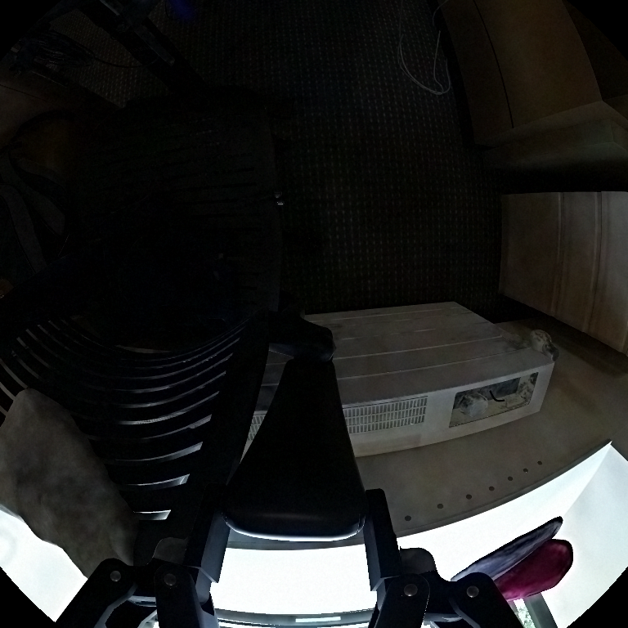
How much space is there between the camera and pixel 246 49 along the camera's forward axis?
2.048 feet

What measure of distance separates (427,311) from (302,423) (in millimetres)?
680

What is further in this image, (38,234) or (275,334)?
(38,234)

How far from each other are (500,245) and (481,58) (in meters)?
0.68

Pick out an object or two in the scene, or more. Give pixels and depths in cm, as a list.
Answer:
- black chair (293, 468): 9.4 cm

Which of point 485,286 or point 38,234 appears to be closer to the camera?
point 38,234

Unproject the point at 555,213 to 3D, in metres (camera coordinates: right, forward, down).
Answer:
(0.711, 0.560, -0.295)

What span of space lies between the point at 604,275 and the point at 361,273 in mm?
740

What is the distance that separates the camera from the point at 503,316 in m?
0.93

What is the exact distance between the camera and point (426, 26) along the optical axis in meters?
0.59

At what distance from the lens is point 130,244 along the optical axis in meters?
0.41

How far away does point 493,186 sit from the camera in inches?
31.36

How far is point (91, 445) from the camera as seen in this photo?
0.665ft

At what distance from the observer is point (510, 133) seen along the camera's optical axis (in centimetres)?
53.3

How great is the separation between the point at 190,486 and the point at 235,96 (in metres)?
0.53

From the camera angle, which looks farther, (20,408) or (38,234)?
(38,234)

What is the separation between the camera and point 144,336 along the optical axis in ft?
1.64

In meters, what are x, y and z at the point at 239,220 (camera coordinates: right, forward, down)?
(-0.125, 0.441, -0.158)
